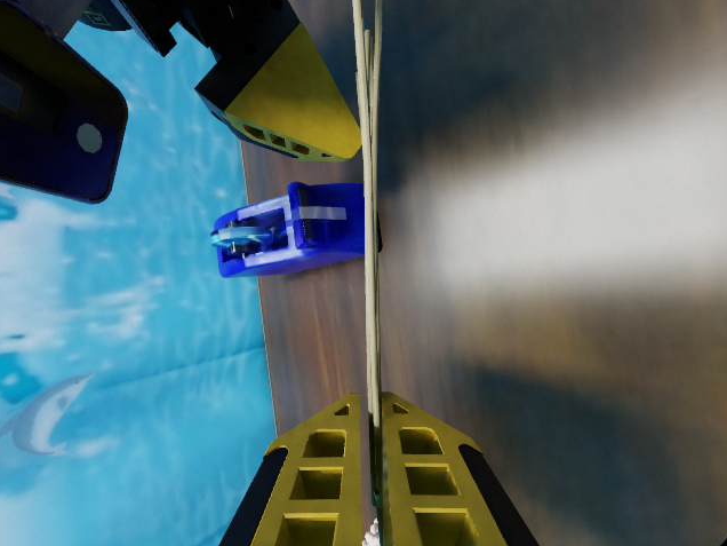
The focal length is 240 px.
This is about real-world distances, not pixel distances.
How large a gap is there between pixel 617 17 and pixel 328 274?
0.721ft

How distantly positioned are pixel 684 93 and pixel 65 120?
208 millimetres

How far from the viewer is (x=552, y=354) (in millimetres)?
122

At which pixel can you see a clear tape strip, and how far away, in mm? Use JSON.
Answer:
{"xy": [322, 211], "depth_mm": 148}

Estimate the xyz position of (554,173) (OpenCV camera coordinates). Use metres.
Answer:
(0.092, -0.047, 0.116)

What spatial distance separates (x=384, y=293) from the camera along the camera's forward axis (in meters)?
0.190

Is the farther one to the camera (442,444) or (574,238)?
(574,238)

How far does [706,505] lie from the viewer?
0.306ft

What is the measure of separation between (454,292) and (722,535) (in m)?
0.132

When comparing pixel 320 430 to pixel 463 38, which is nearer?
pixel 320 430

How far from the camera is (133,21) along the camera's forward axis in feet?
0.301

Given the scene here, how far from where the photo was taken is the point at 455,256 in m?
0.151

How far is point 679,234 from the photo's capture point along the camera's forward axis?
0.093m

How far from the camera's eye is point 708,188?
0.088 metres

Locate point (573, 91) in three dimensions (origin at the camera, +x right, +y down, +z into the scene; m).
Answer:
(0.095, -0.082, 0.110)

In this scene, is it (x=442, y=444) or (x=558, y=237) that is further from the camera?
(x=558, y=237)

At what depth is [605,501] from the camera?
0.112 metres

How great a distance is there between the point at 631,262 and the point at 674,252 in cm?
1.2
